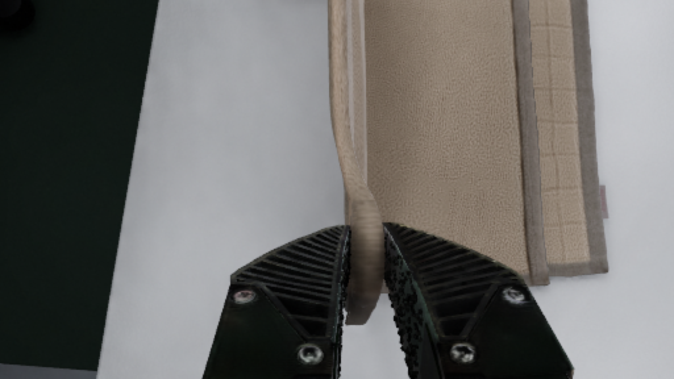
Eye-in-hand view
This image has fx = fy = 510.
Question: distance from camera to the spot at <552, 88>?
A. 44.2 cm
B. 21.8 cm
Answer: A. 44.2 cm

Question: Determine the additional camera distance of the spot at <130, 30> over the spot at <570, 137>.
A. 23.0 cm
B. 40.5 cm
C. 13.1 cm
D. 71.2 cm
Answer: B. 40.5 cm

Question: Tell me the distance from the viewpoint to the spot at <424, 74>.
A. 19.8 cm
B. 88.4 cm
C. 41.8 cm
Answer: C. 41.8 cm

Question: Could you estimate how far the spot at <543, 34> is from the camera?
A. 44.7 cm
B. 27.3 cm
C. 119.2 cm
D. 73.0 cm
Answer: A. 44.7 cm

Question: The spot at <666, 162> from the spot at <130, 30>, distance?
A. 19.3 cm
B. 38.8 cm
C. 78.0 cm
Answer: C. 78.0 cm

